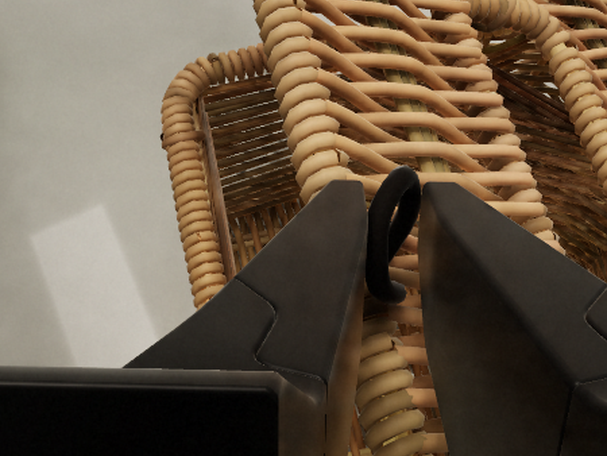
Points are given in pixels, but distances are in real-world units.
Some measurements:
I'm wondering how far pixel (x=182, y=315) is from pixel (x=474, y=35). 16 cm.
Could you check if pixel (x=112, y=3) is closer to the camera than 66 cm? Yes.
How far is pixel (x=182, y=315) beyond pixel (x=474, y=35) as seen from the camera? 12 cm.
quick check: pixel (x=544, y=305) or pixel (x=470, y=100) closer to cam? Pixel (x=544, y=305).
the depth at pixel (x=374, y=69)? 15 cm.
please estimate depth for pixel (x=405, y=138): 25 cm.
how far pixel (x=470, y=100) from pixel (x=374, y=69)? 2 cm.
